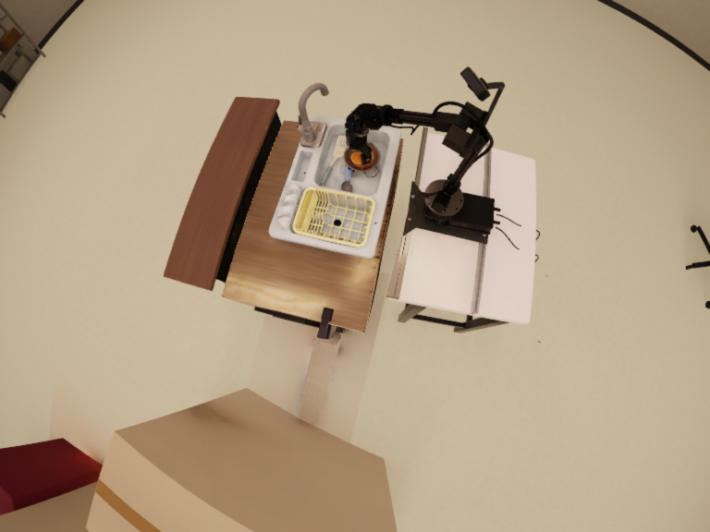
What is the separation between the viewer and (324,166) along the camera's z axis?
3.030 ft

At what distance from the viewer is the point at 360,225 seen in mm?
869

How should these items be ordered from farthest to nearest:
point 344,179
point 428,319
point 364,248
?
point 428,319
point 344,179
point 364,248

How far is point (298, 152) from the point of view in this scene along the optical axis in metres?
0.871

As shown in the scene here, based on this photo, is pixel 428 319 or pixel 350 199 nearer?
pixel 350 199

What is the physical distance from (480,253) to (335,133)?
0.542 meters

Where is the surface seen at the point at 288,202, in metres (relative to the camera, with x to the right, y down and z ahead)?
(-0.166, -0.159, 0.823)

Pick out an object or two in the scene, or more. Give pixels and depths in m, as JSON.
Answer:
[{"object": "yellow dish rack", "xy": [312, 198], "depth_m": 0.831}]

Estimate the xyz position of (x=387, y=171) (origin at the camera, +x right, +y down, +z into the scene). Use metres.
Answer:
(0.085, -0.246, 0.849)

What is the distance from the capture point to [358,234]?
864 mm

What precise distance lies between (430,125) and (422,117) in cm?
2.2

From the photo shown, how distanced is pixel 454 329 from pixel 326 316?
93.3 cm

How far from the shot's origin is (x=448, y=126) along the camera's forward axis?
1.850 ft

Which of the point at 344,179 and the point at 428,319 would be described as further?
the point at 428,319

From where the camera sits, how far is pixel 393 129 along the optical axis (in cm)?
88.2

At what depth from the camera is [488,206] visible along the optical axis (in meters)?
0.861

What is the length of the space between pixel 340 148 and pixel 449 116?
0.434 metres

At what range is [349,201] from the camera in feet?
2.803
